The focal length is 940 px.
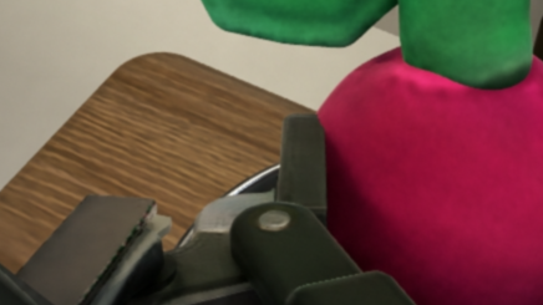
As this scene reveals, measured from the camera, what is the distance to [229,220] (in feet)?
0.442

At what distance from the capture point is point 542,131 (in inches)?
5.77

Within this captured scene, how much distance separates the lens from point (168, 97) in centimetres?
30.5

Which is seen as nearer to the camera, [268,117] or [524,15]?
[524,15]

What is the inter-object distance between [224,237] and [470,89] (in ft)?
0.153

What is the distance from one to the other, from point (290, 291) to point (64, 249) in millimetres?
27

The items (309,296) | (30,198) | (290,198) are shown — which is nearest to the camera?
(309,296)

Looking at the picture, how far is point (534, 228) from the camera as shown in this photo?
0.460ft

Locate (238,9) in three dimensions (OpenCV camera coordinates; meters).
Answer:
(-0.005, -0.024, 0.156)

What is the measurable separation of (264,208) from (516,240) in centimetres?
4.0

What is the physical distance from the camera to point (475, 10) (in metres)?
0.143

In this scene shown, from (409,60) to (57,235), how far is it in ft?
0.220

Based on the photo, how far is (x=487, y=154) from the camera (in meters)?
0.142

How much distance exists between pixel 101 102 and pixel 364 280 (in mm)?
214

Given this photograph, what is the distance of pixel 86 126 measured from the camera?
29.8 cm

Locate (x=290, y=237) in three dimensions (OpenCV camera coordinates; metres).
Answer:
(0.002, 0.011, 0.120)

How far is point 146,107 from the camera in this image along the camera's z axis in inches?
11.90

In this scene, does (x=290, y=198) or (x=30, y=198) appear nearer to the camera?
(x=290, y=198)

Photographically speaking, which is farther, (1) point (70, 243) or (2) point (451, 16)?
(2) point (451, 16)

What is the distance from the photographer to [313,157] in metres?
0.146

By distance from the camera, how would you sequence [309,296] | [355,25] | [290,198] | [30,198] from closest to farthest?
[309,296] → [290,198] → [355,25] → [30,198]

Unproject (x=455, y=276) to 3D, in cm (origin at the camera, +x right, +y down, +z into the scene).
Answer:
(2.8, 1.9, 14.1)

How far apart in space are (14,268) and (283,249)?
0.166 m
